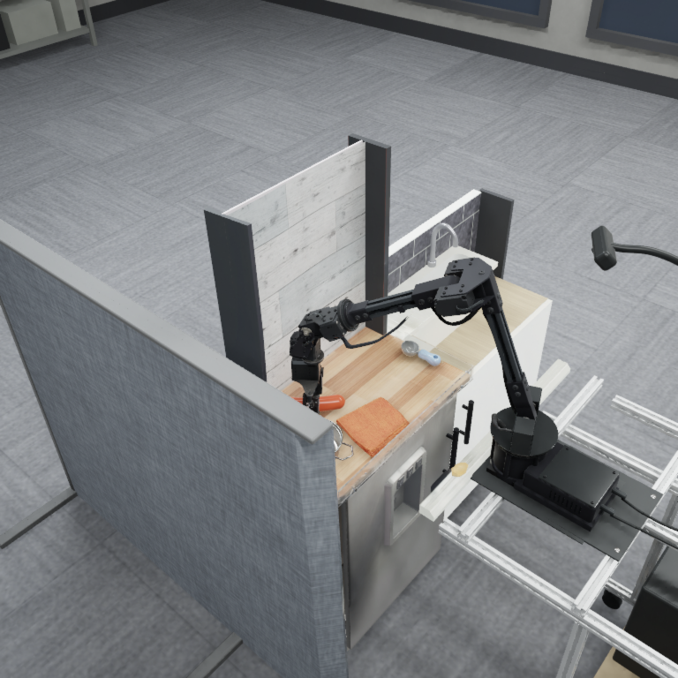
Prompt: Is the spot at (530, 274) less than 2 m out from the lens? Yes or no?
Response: no

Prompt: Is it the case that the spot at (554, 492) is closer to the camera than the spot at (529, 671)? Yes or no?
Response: yes

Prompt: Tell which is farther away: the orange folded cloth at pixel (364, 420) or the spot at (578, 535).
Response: the orange folded cloth at pixel (364, 420)

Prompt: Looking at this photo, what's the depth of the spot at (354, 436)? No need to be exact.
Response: 1.3 m

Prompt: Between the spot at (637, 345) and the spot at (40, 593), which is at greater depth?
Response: the spot at (637, 345)

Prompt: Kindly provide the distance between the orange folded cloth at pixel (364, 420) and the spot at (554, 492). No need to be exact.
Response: 0.4 m

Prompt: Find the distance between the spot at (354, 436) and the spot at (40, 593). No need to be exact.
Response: 1.0 m

